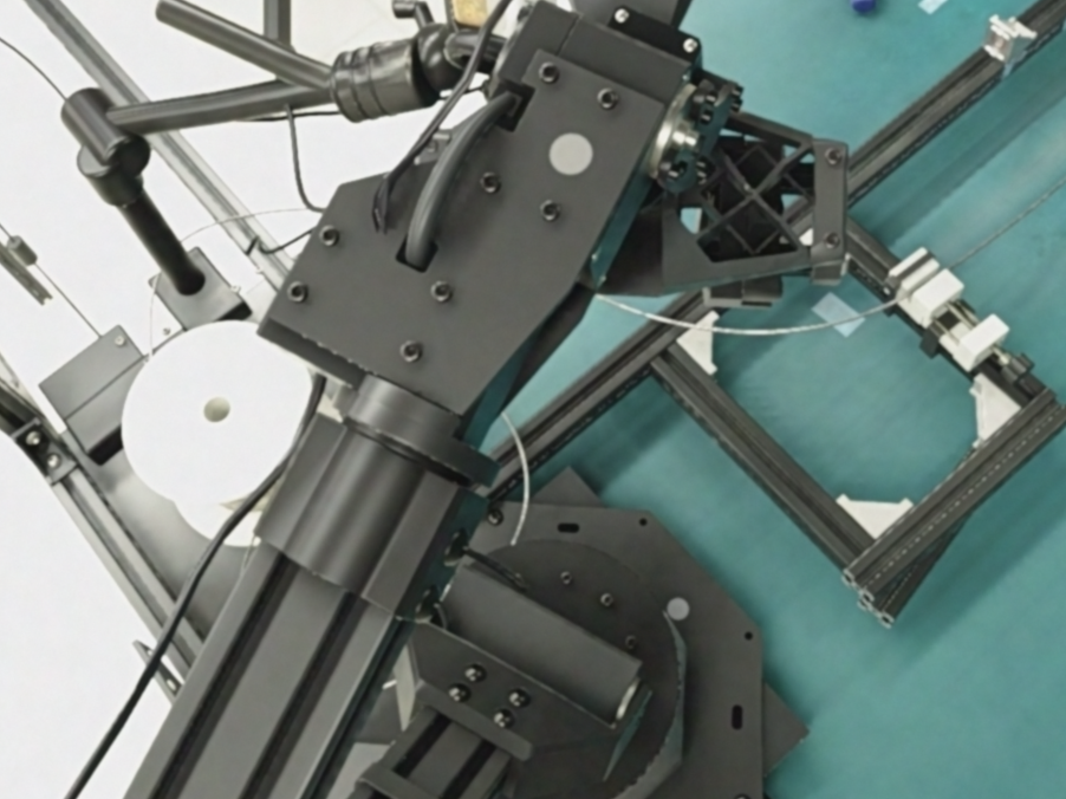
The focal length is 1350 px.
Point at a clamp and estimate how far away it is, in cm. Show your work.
Pixel: (947, 322)
Endpoints: (927, 355), (973, 308)
Span in the image = √((973 - 927)² + (355 - 308)²) = 66 px
Actual span ≈ 3.8 cm
Depth = focal length × actual span / span in the image = 1350 × 3.8 / 66 = 77.7 cm
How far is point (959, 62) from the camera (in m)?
0.87
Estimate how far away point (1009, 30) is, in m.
0.80
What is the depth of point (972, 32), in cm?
88.0
